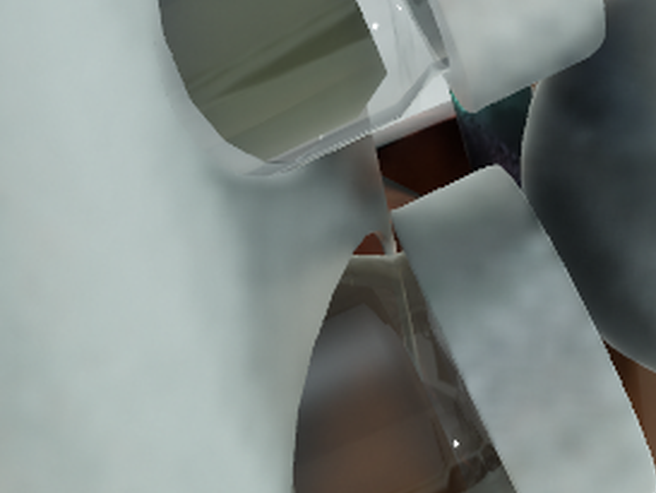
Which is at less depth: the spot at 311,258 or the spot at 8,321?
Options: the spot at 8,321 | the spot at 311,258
the spot at 8,321
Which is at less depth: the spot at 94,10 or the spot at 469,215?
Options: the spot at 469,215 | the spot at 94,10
the spot at 94,10
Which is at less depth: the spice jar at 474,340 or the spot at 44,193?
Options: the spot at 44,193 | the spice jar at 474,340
the spot at 44,193
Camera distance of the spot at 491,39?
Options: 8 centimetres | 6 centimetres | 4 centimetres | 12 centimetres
12 centimetres
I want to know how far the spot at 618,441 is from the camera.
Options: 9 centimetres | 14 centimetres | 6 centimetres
14 centimetres
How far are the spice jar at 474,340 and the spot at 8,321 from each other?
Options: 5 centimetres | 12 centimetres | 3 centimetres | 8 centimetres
5 centimetres
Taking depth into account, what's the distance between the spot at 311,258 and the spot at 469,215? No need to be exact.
2 centimetres
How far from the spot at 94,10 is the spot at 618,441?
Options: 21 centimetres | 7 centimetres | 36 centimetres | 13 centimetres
7 centimetres
